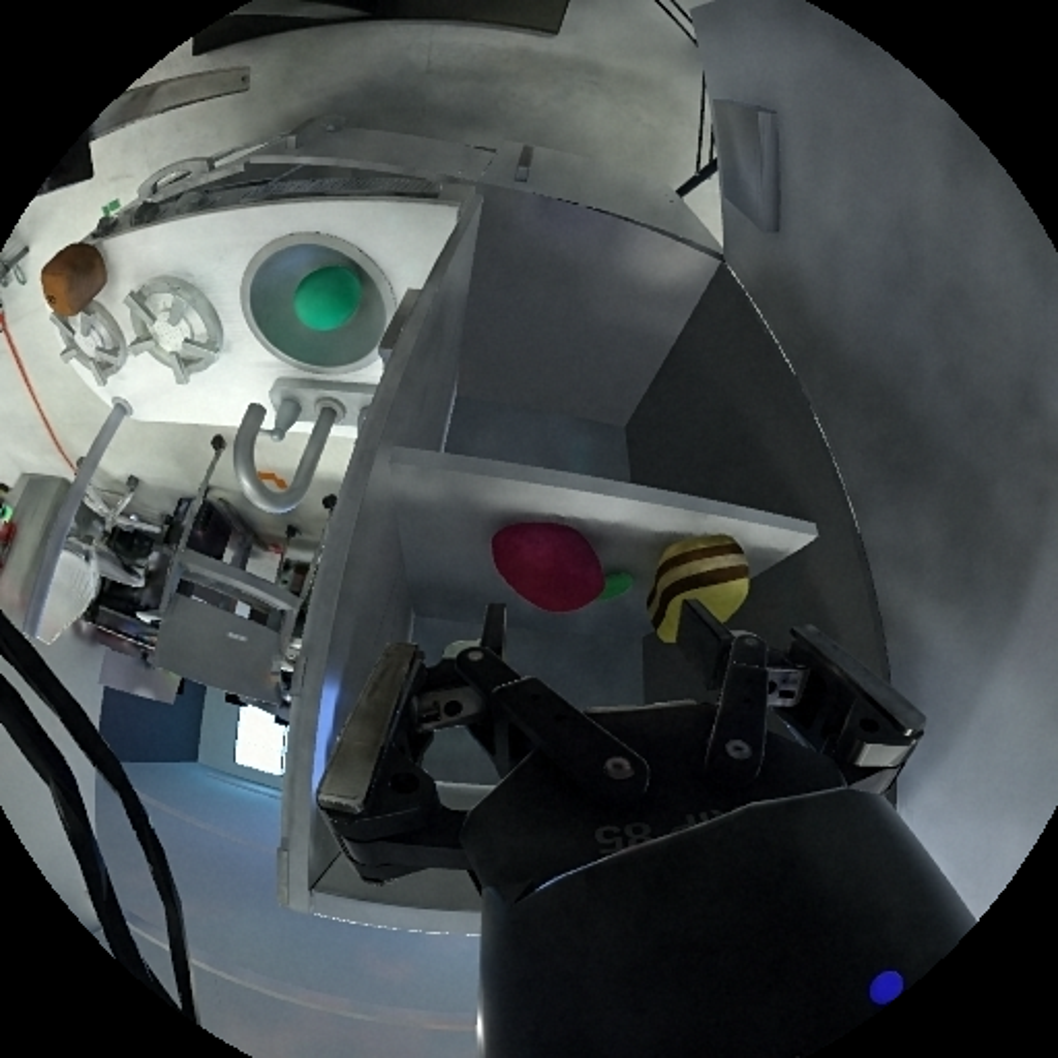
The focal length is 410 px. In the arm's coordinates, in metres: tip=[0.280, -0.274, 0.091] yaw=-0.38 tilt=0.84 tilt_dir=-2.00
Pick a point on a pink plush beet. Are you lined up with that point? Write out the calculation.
Pink plush beet: at (534, 554)
Going straight down, the gripper lands at: (588, 509)
Gap right in the picture ≈ -0.024 m
Gap up in the picture ≈ 0.004 m
Picture right, in the arm's axes = (cos(yaw), sin(yaw)) = (cos(-0.38), sin(-0.38)) = (0.929, -0.371)
Picture up, in the arm's axes = (-sin(yaw), cos(yaw)) = (0.371, 0.929)
Move = gap right · picture right + gap up · picture up = -0.024 · (0.929, -0.371) + 0.004 · (0.371, 0.929) = (-0.021, 0.013) m
New position = tip + move = (0.280, -0.274) + (-0.021, 0.013) = (0.259, -0.261) m
Length of the move = √((-0.021)² + 0.013²) = 0.025 m
Lined up (within 0.02 m)? 0.025 ≥ 0.02, so no
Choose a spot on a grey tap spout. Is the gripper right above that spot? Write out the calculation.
Grey tap spout: at (242, 441)
Going straight down, the gripper lands at: (588, 509)
Gap right in the picture ≈ -0.268 m
Gap up in the picture ≈ -0.051 m (measured in the arm's xy plane; from this camera angle, the point appears above the landing spot)
Picture right, in the arm's axes = (cos(yaw), sin(yaw)) = (cos(-0.38), sin(-0.38)) = (0.929, -0.371)
Picture up, in the arm's axes = (-sin(yaw), cos(yaw)) = (0.371, 0.929)
Move = gap right · picture right + gap up · picture up = -0.268 · (0.929, -0.371) + (-0.051) · (0.371, 0.929) = (-0.268, 0.052) m
New position = tip + move = (0.280, -0.274) + (-0.268, 0.052) = (0.012, -0.222) m
Length of the move = √((-0.268)² + 0.052²) = 0.273 m
Lined up (within 0.02 m)? 0.273 ≥ 0.02, so no
